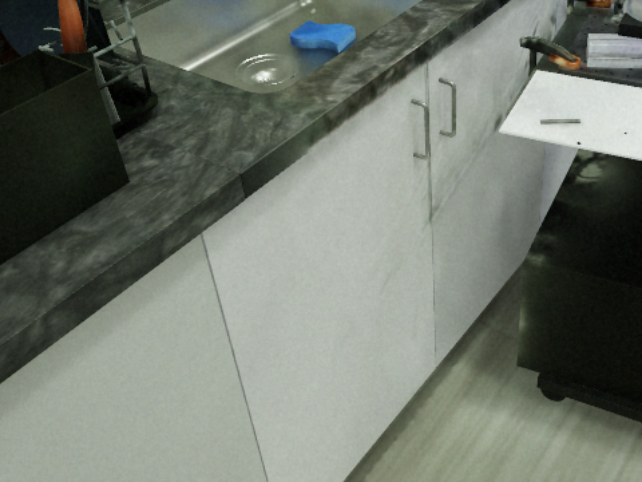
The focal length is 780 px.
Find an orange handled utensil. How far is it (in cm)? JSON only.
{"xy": [76, 44], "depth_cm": 88.5}
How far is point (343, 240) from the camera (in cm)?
117.5
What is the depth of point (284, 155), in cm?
97.3
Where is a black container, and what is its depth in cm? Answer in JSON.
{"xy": [46, 101], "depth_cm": 78.2}
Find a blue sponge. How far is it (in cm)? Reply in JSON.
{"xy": [320, 34], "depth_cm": 148.7}
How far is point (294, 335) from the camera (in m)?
1.148
